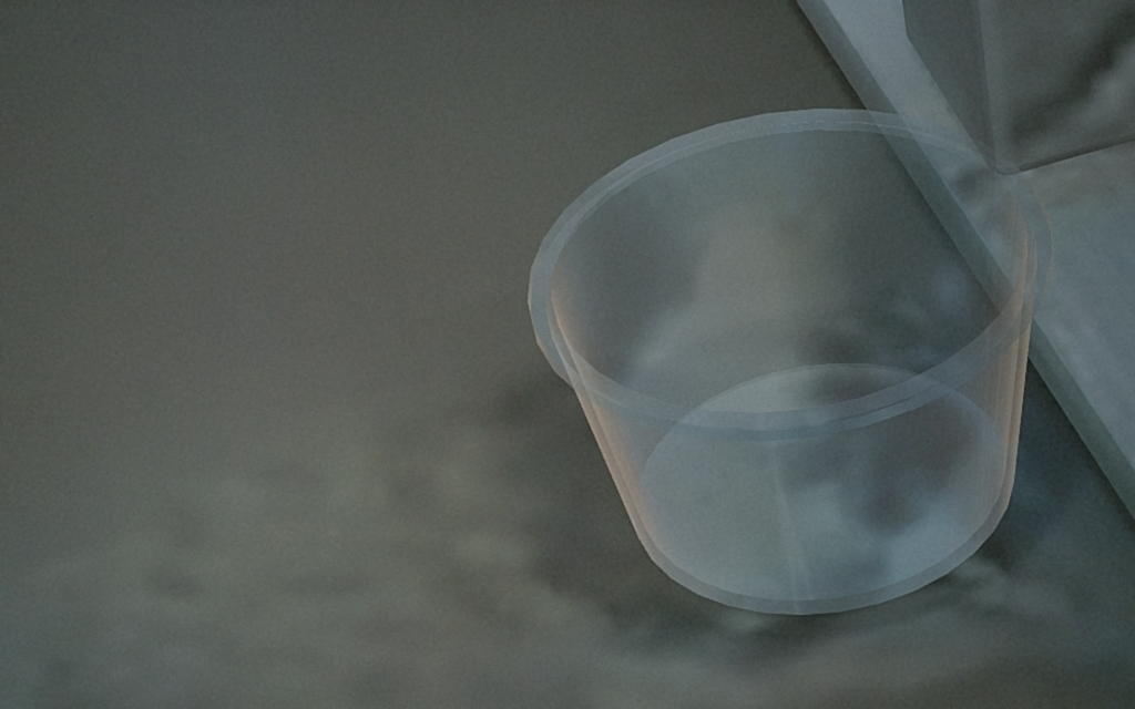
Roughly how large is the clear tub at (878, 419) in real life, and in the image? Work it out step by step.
True span ≈ 13.6 cm
Edges: (730, 605), (820, 108)
Span in the image = √((820 - 730)² + (605 - 108)²) = 505 px
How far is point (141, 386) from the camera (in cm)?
117.1
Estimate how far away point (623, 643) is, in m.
1.055
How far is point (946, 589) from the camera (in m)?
1.052
